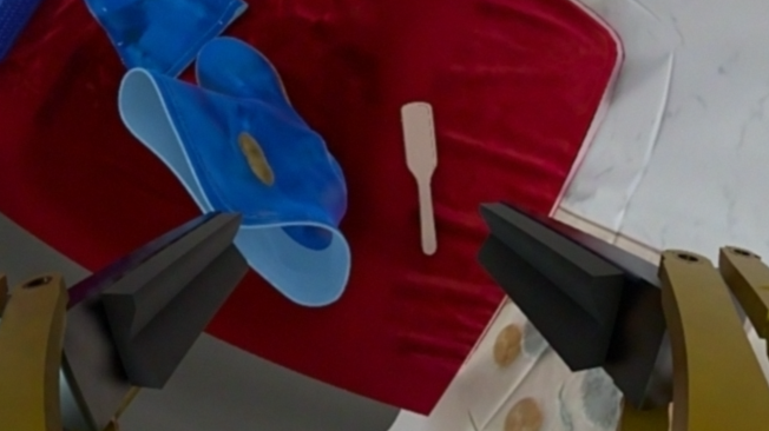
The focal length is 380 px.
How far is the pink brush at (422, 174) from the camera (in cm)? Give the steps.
True size ≈ 17.2 cm
Endpoints: (415, 102), (430, 254)
Apparent size = √((430 - 415)² + (254 - 102)²) = 153 px
Distance from the camera = focal length · true size / apparent size = 380 · 17.2 / 153 = 42.7 cm
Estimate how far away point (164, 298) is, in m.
0.070
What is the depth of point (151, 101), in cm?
17.6
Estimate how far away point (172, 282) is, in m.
0.071
